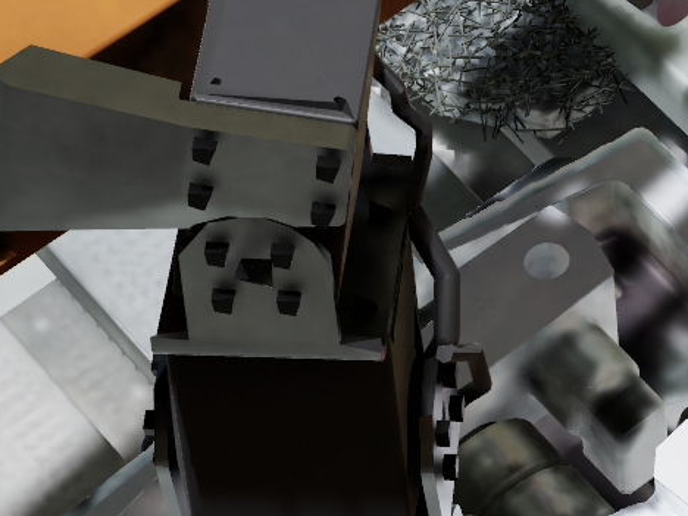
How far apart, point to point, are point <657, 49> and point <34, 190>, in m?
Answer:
0.352 metres
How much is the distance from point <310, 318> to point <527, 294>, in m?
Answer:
0.209 metres
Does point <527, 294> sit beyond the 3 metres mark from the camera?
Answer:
no
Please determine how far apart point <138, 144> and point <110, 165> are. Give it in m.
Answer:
0.006 metres
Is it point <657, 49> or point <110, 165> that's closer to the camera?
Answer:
point <110, 165>
